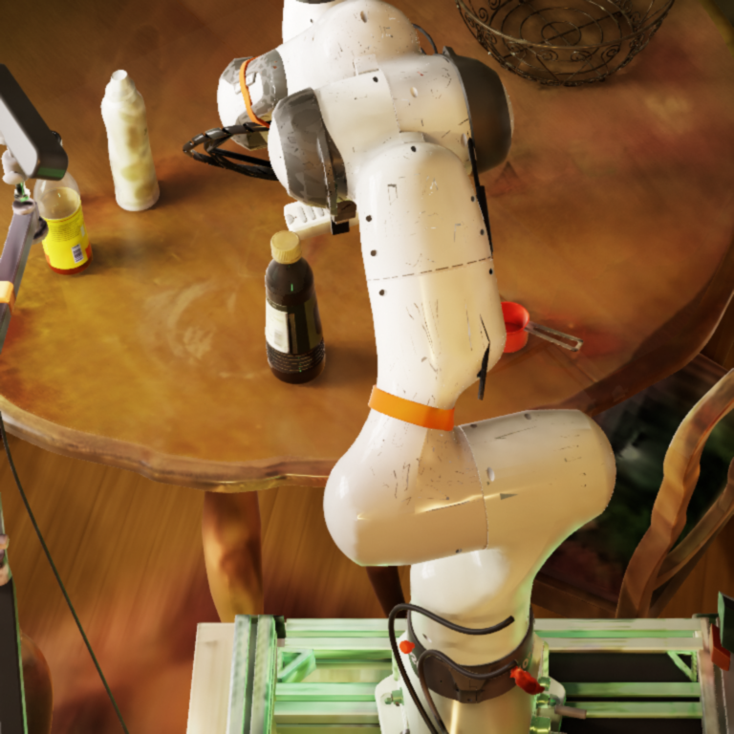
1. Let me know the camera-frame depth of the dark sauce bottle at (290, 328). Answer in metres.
2.22
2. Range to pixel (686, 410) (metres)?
2.59
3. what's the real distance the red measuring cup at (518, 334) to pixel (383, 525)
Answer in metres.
0.69
